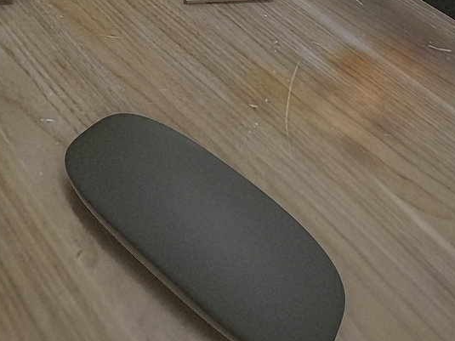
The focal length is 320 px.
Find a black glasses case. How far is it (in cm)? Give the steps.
Position in the image: (264, 255)
Endpoints: (167, 286), (255, 185)
Size in pixels = √((255 − 167)² + (286 − 185)²) = 134 px
Real size ≈ 6.4 cm
Depth = focal length × real size / size in pixels = 320 × 6.4 / 134 = 15.3 cm
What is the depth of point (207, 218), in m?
0.151
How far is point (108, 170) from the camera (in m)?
0.164
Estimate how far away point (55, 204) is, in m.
0.186
